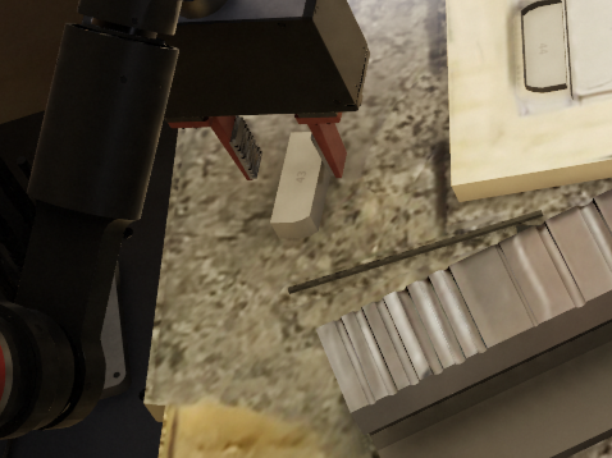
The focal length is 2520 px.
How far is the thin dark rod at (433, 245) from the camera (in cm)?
151.6
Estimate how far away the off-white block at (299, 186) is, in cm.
152.2
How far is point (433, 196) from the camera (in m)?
1.529
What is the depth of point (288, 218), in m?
1.527
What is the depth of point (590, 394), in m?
1.403
